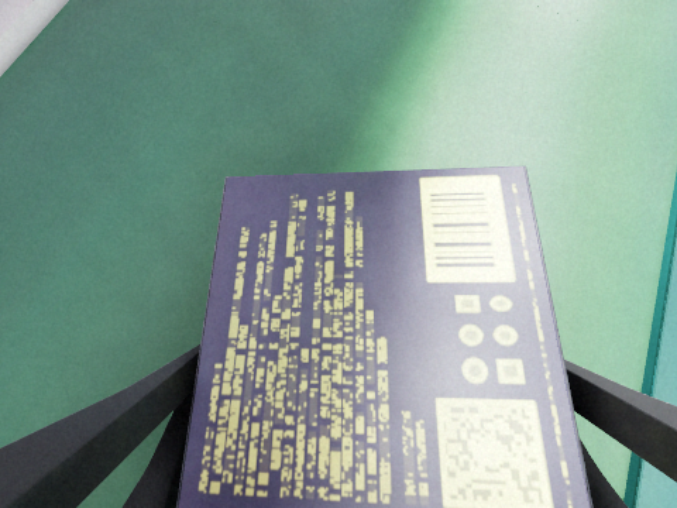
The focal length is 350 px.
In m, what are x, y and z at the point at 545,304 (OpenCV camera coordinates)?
(0.052, 0.012, 0.088)

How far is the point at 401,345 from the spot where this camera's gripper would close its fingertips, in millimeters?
31

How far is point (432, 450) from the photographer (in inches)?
3.12

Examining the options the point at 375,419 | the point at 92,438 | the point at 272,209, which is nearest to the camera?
the point at 92,438

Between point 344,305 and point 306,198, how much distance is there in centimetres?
3.5

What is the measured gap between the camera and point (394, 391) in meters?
0.084

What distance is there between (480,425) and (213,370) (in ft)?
0.216

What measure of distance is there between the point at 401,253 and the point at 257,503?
0.069m

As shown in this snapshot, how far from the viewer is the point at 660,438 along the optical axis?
0.067 metres

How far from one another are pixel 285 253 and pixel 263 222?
0.041ft

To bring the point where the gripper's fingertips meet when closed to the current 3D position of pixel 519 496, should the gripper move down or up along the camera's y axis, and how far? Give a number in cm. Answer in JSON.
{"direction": "down", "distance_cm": 1.7}

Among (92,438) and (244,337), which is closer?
(92,438)

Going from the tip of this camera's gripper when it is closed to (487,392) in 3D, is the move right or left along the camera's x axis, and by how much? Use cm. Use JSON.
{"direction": "right", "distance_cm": 2.6}

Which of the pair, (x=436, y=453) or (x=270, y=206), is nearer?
(x=436, y=453)

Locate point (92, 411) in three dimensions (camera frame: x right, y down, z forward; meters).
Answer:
(-0.049, 0.031, 0.069)

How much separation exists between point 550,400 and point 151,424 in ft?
0.299

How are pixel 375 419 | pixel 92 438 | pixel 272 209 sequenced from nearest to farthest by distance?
pixel 92 438 < pixel 375 419 < pixel 272 209

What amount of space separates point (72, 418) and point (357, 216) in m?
0.079

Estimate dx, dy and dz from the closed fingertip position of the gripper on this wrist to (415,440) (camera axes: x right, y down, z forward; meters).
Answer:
(0.009, 0.008, -0.036)

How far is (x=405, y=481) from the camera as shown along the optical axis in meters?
0.078

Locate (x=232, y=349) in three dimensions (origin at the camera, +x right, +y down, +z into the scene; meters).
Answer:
(-0.028, 0.025, 0.091)

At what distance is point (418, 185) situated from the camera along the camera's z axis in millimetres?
103

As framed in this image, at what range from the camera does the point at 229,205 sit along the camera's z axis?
0.106 metres

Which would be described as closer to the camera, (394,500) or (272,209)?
(394,500)

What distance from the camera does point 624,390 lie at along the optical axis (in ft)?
0.262

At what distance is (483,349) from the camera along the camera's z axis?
8.6cm

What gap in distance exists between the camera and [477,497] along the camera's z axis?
0.075 metres
